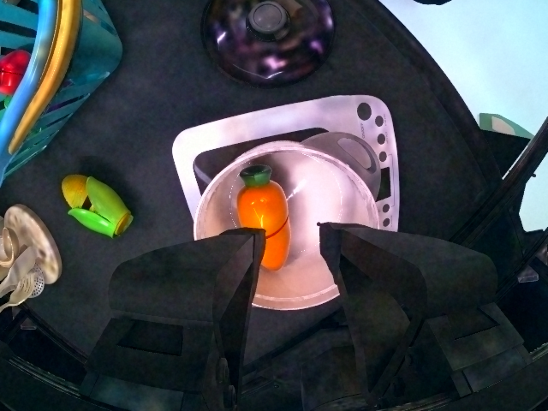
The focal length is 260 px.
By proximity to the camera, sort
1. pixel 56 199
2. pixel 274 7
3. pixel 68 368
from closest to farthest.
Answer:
pixel 274 7 < pixel 56 199 < pixel 68 368

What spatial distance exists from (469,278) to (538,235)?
1.446ft

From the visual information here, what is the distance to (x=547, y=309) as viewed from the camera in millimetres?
203

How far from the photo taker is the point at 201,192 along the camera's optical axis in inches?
8.14

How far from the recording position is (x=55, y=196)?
249 mm

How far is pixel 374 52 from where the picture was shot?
189 mm

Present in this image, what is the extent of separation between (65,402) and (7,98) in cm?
35.2

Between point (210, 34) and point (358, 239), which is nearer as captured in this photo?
point (358, 239)

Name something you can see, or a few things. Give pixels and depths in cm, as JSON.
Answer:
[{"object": "toy ladle", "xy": [13, 254], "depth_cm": 21.5}, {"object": "light blue basket", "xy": [68, 40], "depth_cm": 8.1}, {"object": "toy turner", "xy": [14, 276], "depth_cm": 21.3}, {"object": "orange carrot", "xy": [281, 248], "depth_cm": 18.4}]

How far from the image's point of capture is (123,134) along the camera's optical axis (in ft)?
0.72

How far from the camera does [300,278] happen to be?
0.20 m

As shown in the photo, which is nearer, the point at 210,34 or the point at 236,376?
the point at 236,376

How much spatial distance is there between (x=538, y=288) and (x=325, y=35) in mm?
462

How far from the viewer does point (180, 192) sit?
0.801 ft

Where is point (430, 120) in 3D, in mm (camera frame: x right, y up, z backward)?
(150, 82, -210)

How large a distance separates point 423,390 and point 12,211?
467 mm

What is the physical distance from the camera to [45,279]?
0.29 meters

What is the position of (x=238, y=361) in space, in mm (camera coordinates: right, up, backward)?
(-10, -45, -65)
